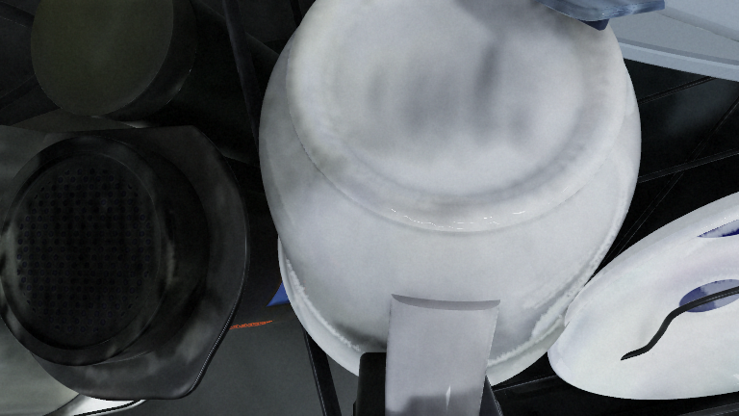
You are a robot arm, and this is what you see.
The spot at pixel (543, 390) closer than 50 cm to the lens? Answer yes or no.
Answer:
Yes.
Give an estimate of the distance between the spot at pixel (182, 13) and the spot at pixel (543, 390). No need to be exact.
Answer:
Approx. 20 cm.
Given the spot at pixel (507, 415) and the spot at pixel (170, 83), return the one closer to the camera.
Answer:
The spot at pixel (170, 83).
What is the true 3D distance from the spot at pixel (507, 415) to the spot at pixel (70, 48)? No need to be exact.
Answer:
Approx. 22 cm.
How far away does the spot at pixel (494, 164) sit from the point where this was shot? No need to be exact.
Answer:
Approx. 12 cm.
